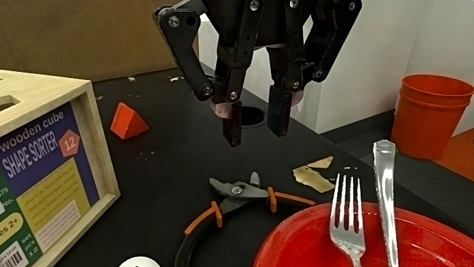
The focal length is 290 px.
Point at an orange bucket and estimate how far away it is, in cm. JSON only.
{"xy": [423, 111], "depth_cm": 146.8}
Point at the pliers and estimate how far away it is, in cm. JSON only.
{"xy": [232, 192], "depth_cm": 31.5}
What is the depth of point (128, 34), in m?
0.648
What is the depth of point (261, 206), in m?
0.313
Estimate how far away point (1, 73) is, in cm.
29.7
